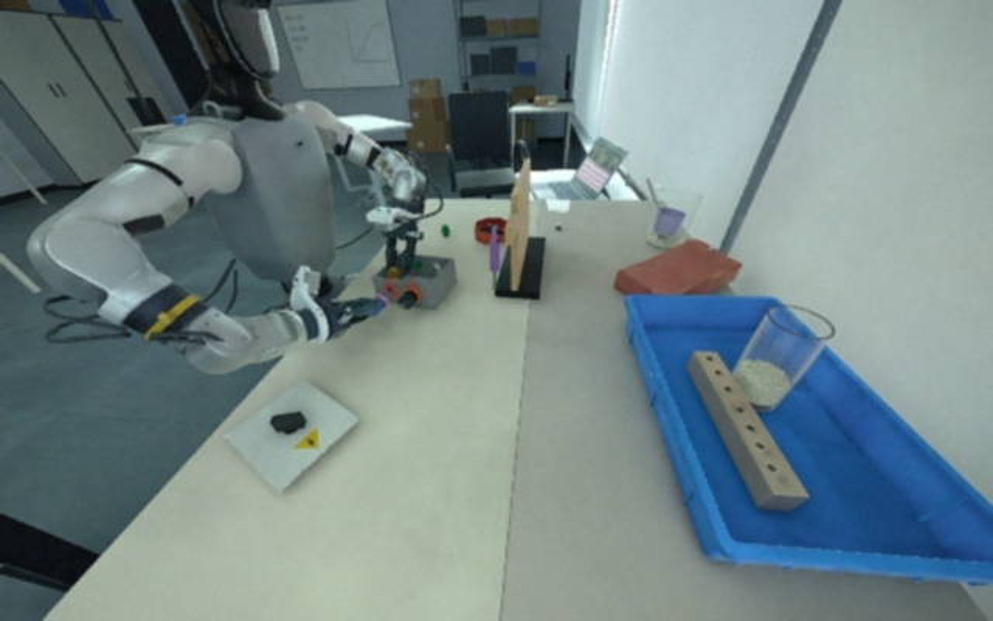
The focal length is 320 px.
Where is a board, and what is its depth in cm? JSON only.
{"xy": [514, 270], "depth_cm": 60.4}
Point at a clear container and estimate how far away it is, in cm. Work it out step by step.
Pixel: (671, 215)
Edges: (656, 246), (675, 188)
Size in the image = sqrt((675 - 656)**2 + (246 - 188)**2) = 61 px
Physical size ~ 15.2 cm
Depth = focal length * physical size / size in the image = 320 * 15.2 / 61 = 79.7 cm
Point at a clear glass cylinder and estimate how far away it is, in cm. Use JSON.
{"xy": [757, 367], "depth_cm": 38.8}
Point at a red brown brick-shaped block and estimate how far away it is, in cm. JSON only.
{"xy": [681, 275], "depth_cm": 61.9}
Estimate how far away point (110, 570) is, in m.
0.310
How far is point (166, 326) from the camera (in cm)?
34.0
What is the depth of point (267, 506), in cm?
35.1
